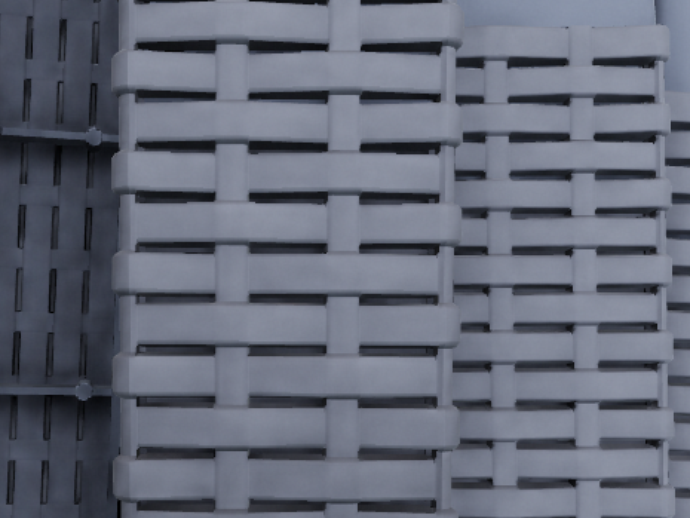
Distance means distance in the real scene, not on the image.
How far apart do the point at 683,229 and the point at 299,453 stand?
0.400ft

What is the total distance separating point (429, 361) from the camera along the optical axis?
0.15 meters

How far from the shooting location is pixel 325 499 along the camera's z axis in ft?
0.49

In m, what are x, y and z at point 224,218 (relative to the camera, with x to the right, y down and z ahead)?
(-0.021, -0.007, 0.151)

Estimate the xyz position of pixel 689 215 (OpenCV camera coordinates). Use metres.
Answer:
(0.084, -0.010, 0.225)

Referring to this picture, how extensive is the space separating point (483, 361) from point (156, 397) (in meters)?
0.09

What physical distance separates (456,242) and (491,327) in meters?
0.06

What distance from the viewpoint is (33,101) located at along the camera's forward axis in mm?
245

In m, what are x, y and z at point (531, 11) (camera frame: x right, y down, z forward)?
(0.044, -0.059, 0.216)

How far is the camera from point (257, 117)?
15.3cm

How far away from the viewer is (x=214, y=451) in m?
0.15

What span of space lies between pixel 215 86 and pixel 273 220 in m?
0.03

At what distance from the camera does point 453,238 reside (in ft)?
0.51

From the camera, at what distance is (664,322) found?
212mm

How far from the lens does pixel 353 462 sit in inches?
5.92

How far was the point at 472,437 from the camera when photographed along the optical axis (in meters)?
0.20
